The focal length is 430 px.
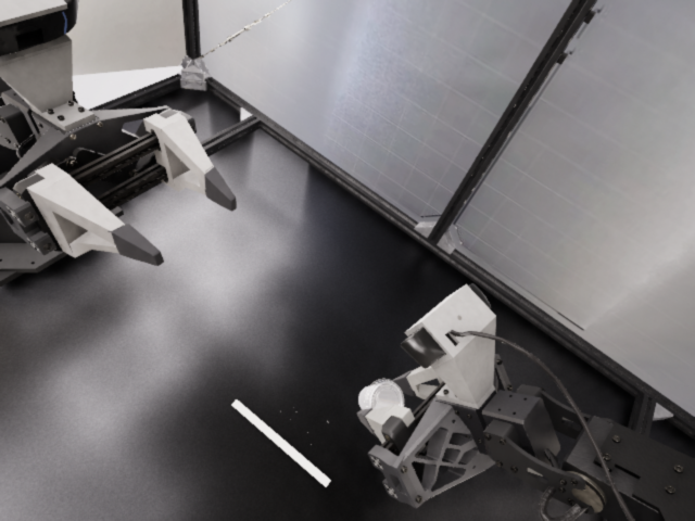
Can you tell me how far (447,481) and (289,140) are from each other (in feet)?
2.098

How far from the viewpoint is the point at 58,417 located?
1.586 feet

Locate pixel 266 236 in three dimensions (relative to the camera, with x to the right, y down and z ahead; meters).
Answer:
(-0.130, -0.039, 0.694)

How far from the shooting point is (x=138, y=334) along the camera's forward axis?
1.826ft

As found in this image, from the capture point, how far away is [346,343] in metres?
0.617

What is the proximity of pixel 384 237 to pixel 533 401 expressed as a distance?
47.1cm

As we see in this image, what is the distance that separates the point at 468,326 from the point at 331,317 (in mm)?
344

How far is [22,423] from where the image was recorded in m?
0.472

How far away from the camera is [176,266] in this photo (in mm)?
625

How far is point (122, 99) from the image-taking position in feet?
2.542

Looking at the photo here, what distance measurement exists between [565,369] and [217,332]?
531 millimetres

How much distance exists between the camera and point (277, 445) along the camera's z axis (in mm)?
518

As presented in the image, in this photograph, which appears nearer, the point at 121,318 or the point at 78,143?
the point at 78,143

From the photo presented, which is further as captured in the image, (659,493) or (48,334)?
(48,334)

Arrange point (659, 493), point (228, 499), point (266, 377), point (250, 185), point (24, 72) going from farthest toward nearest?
point (250, 185)
point (266, 377)
point (228, 499)
point (24, 72)
point (659, 493)

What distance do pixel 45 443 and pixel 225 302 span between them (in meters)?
0.253

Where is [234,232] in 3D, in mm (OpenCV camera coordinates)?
(-180, -44, 683)

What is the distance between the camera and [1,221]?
0.515 metres

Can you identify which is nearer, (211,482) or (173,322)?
(211,482)

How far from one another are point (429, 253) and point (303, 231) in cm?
22.2

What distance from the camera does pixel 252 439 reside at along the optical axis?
0.516 metres

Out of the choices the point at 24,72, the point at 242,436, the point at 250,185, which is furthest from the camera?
the point at 250,185

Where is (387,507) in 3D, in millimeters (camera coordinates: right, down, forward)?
(47, 290, 507)
